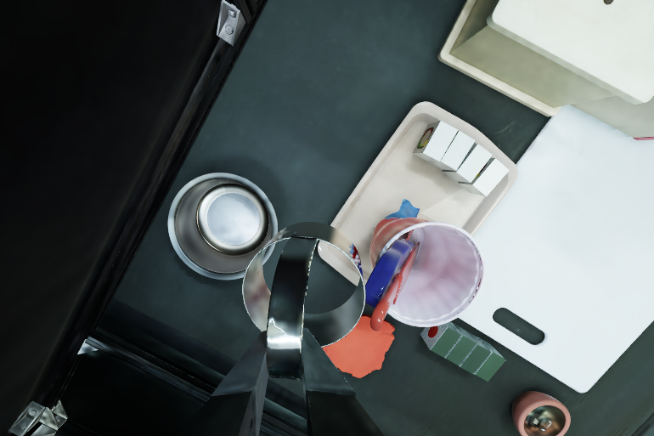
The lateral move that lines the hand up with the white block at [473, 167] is 19 cm to the right.
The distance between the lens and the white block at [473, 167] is 34 cm.
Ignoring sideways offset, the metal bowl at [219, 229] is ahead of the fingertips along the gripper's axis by 24 cm.
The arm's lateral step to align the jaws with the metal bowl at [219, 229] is 10 cm to the left.
